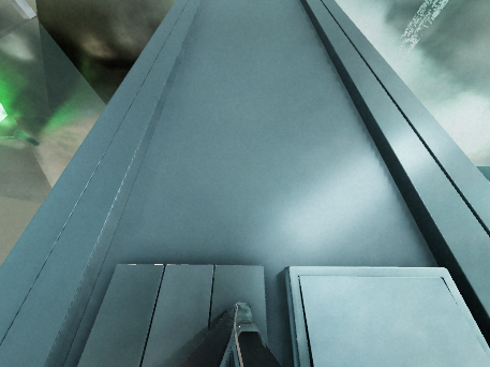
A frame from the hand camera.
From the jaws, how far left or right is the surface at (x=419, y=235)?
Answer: right by 0.121 meters
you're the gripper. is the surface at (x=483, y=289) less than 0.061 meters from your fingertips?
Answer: nope
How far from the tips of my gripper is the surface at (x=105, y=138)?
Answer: 0.167 meters
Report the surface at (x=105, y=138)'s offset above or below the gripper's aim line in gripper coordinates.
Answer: up by 0.109 meters
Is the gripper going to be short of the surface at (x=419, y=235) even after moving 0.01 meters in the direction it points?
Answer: yep
